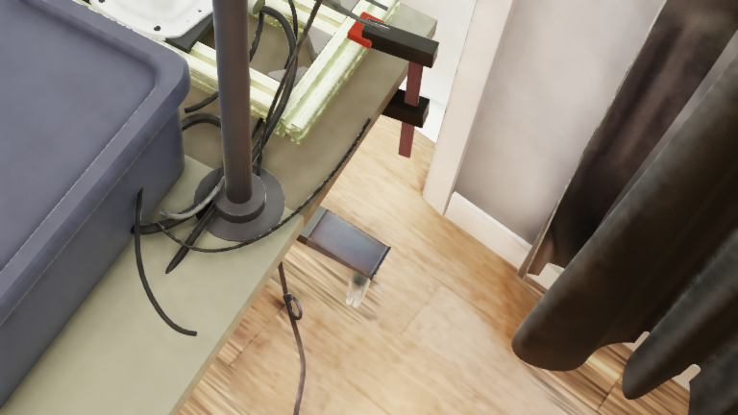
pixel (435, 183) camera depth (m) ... 1.94
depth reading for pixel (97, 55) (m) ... 1.02
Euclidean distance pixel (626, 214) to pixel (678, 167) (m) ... 0.16
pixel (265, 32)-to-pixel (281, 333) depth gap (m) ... 0.59
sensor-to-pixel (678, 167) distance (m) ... 1.23
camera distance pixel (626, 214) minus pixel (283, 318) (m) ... -0.49
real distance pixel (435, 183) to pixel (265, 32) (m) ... 0.75
